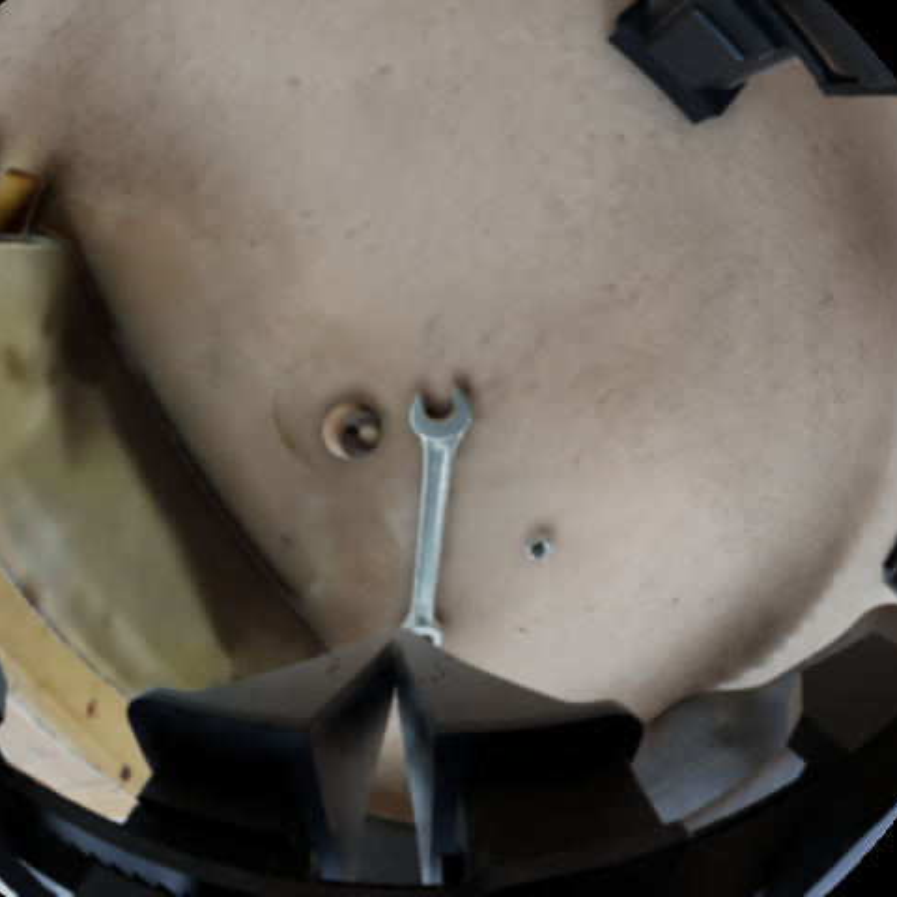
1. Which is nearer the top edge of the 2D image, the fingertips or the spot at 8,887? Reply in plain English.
The fingertips are nearer the top of the 2D image than the spot at 8,887.
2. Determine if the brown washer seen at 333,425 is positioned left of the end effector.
yes
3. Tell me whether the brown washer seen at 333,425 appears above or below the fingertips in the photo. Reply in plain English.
The brown washer seen at 333,425 appears above the fingertips in the photo.
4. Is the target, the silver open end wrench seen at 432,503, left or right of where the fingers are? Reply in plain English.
From what I can see, right.
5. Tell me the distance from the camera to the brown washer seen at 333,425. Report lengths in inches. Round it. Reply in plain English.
7 in from the camera.
